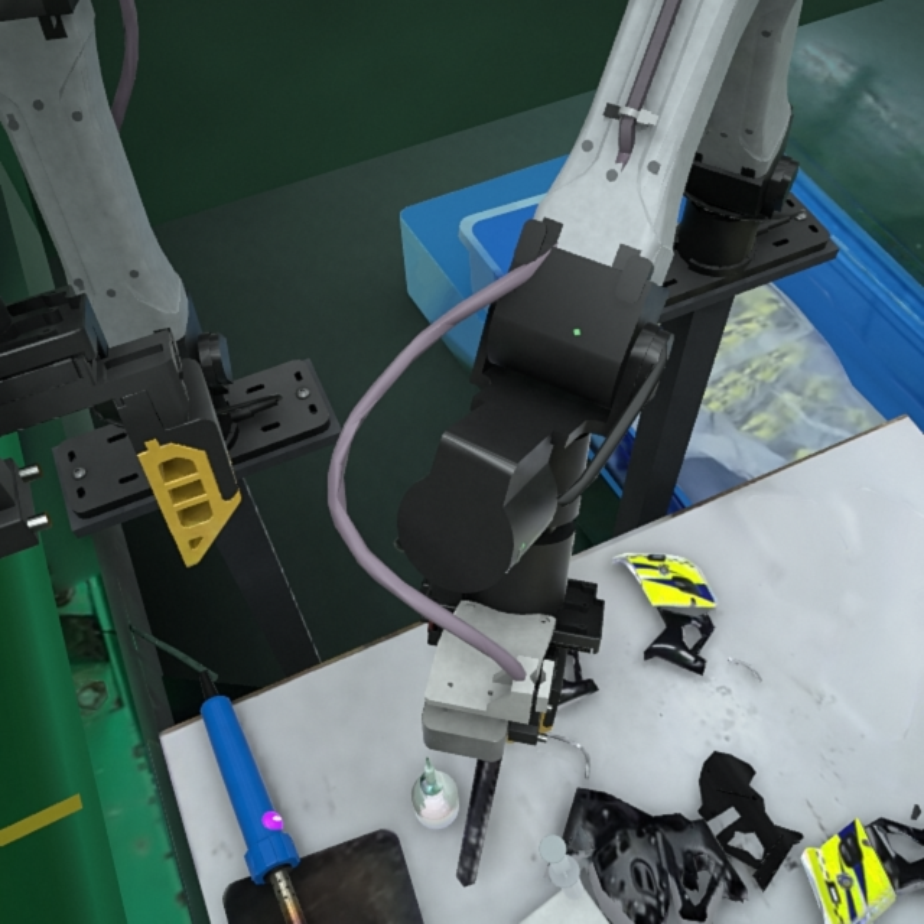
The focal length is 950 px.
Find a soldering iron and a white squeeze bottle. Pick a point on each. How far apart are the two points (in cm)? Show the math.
Soldering iron: pixel (269, 861), depth ≈ 55.1 cm
White squeeze bottle: pixel (443, 800), depth ≈ 55.8 cm
Gap across the image ≈ 10.6 cm
Depth gap = 55.8 - 55.1 = 0.7 cm
Distance = √(gap across the image² + depth gap²) = √(10.6² + 0.7²) = 10.6 cm
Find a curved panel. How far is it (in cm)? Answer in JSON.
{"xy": [663, 588], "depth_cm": 65.8}
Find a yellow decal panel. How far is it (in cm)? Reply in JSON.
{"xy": [862, 895], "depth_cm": 54.8}
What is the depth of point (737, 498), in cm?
71.2
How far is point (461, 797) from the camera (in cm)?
60.0
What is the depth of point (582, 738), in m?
0.618
